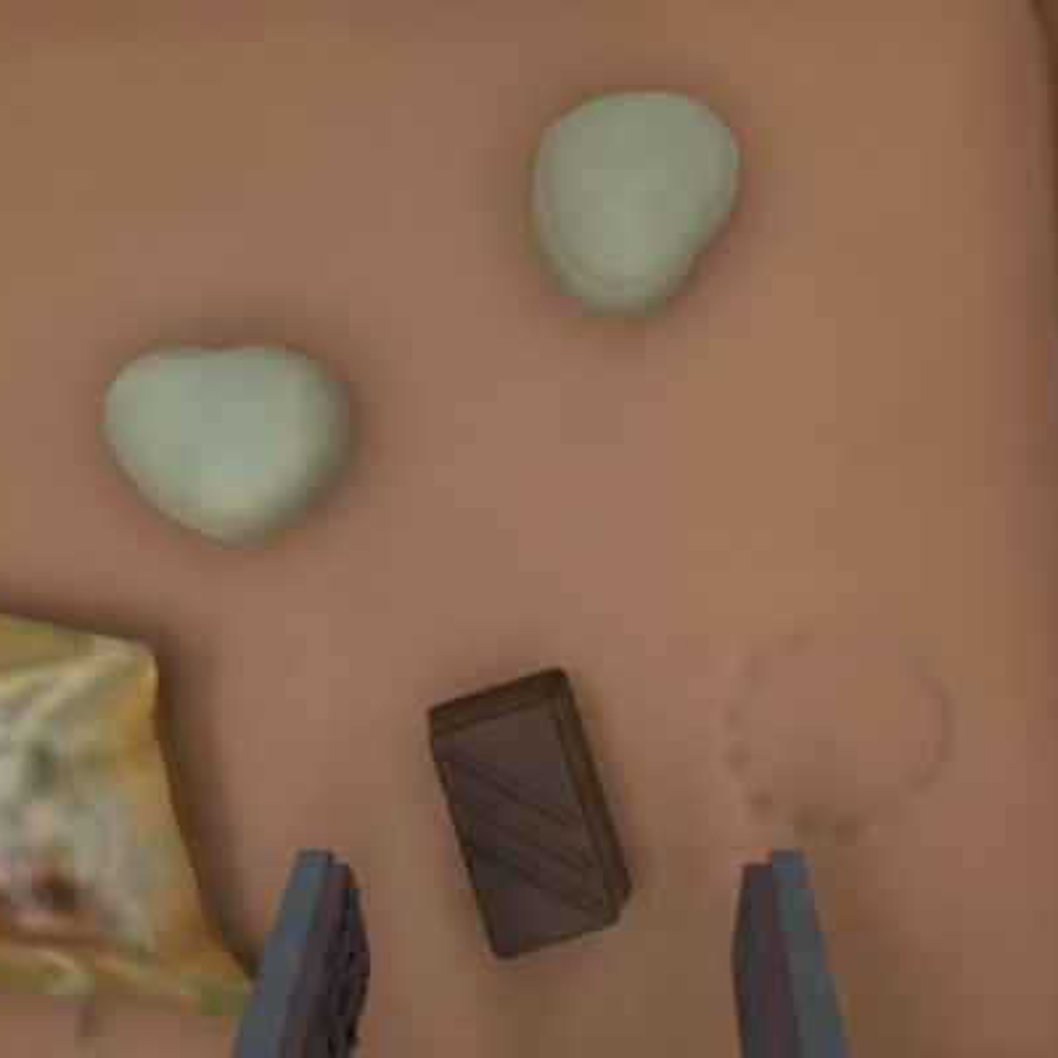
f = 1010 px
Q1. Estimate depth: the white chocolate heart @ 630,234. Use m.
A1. 0.142 m.

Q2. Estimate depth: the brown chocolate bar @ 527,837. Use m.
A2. 0.138 m.

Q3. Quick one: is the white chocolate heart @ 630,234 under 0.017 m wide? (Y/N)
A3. N.

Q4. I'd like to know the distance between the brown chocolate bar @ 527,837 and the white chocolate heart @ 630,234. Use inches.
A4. 3.3 in.

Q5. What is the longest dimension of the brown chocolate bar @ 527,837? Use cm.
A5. 3.6 cm.

